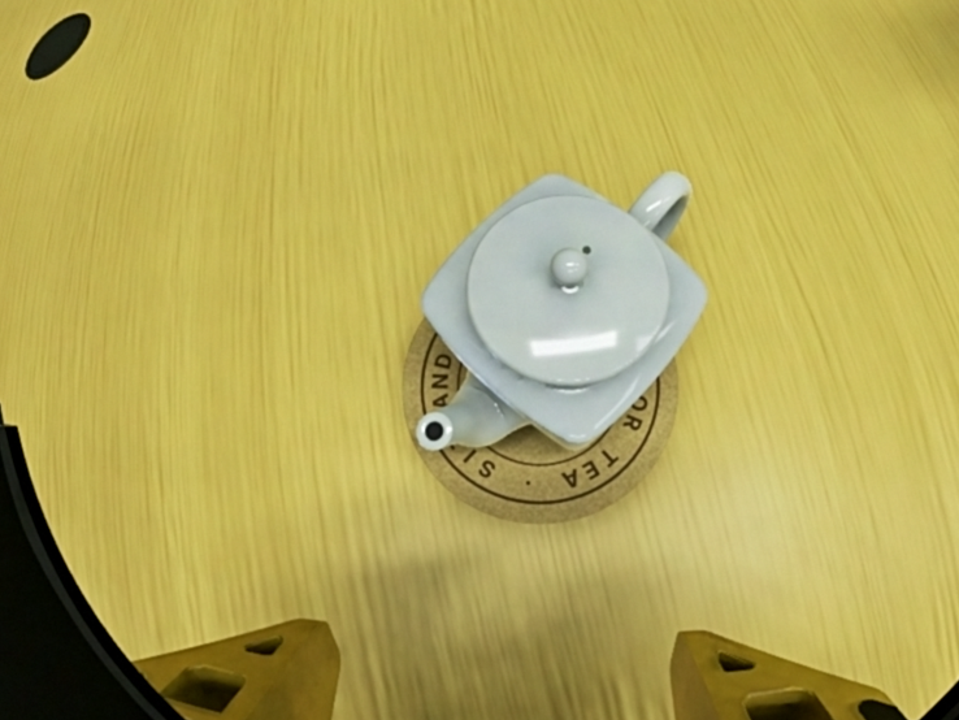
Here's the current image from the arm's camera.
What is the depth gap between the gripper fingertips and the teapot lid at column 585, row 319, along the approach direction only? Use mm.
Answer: Approx. 68mm.
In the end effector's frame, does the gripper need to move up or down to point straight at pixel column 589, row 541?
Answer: In the end effector's frame, the vertical direction toward pixel column 589, row 541 is down.
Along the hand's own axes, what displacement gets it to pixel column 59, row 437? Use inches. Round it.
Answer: It's 8in to the left, 2in down and 4in forward in the gripper's frame.
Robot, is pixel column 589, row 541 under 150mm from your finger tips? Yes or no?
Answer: Yes.
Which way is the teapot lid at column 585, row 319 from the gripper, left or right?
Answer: right
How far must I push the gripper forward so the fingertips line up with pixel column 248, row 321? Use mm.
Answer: Close to 143mm.
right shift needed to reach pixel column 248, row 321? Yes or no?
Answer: No.
